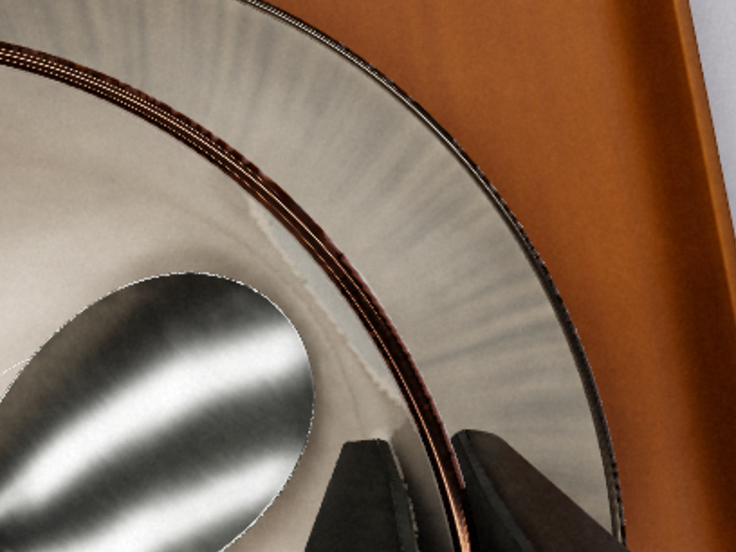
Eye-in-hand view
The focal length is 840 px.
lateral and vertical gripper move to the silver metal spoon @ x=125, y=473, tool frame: left 3.7 cm, down 1.4 cm
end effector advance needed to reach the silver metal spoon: 1.7 cm
